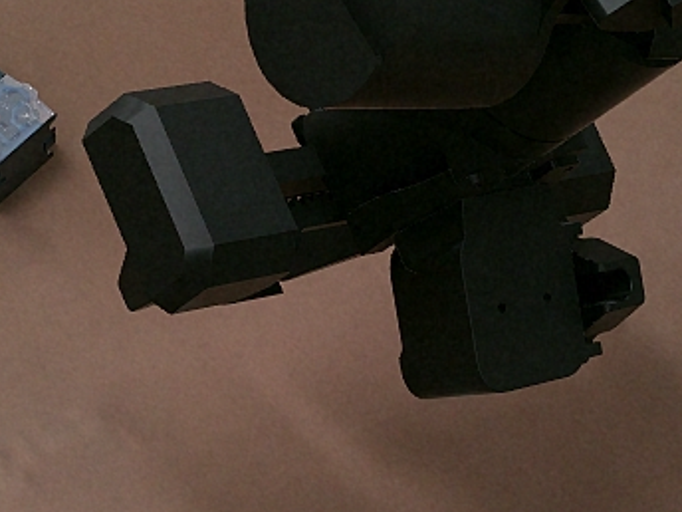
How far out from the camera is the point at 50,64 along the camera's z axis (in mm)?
1258

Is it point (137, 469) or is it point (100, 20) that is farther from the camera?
point (100, 20)

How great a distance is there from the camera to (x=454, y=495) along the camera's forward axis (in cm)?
117.3

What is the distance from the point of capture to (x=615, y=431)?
119.0 cm

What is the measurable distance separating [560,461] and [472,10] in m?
0.324

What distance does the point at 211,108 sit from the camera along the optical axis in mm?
973

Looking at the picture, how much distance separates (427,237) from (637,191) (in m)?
0.278

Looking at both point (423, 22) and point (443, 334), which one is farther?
point (443, 334)

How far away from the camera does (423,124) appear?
97.2 cm

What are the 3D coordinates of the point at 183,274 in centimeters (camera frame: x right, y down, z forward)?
(-4.4, 0.5, 95.3)

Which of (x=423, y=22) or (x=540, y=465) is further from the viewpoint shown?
(x=540, y=465)

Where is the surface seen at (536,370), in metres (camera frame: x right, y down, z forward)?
(0.057, 0.033, 0.992)

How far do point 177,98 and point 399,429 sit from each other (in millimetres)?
248

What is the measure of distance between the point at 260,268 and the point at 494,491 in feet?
0.765

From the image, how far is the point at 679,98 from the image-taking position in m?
1.268

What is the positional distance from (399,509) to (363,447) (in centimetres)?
2.6

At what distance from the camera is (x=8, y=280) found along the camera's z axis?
47.51 inches

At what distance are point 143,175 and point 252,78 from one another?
1.004 ft

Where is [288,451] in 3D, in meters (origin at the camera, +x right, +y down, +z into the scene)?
(-0.018, 0.067, 1.177)

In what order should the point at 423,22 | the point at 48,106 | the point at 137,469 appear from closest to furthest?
the point at 423,22, the point at 137,469, the point at 48,106

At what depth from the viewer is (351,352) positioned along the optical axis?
3.938ft

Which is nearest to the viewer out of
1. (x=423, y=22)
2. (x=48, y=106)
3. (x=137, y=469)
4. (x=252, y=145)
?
(x=423, y=22)

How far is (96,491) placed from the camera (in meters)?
1.164
